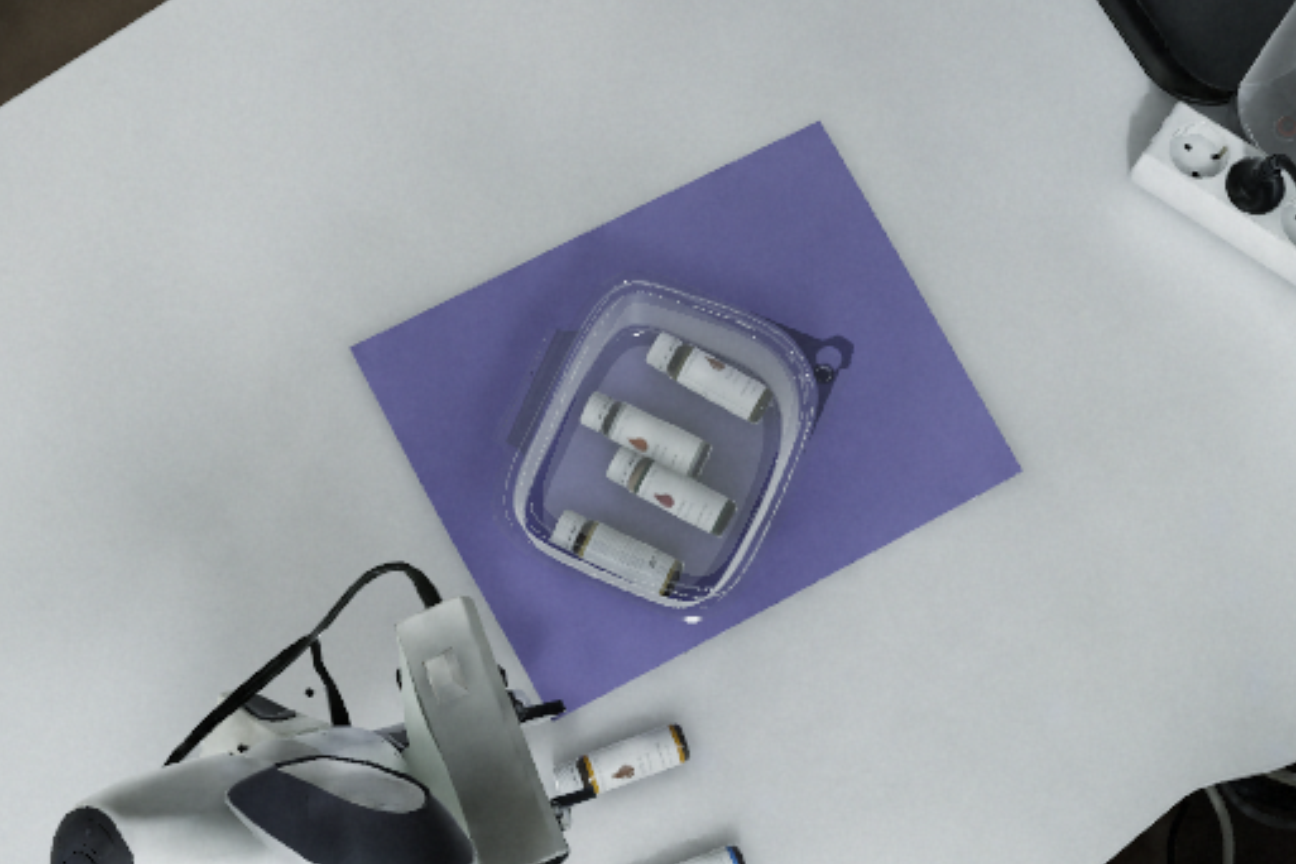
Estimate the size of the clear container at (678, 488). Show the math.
Physical size ≈ 18.8 cm
Edges: (589, 585), (719, 298)
Apparent size = sqrt((719 - 589)^2 + (585 - 298)^2) = 315 px
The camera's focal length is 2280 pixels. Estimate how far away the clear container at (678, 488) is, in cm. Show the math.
Distance from the camera = focal length * physical size / apparent size = 2280 * 18.8 / 315 = 136.1 cm
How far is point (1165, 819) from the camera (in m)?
2.12
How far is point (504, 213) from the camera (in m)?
1.41
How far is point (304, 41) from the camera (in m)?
1.43
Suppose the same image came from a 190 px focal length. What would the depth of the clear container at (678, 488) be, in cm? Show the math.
Distance from the camera = focal length * physical size / apparent size = 190 * 18.8 / 315 = 11.3 cm
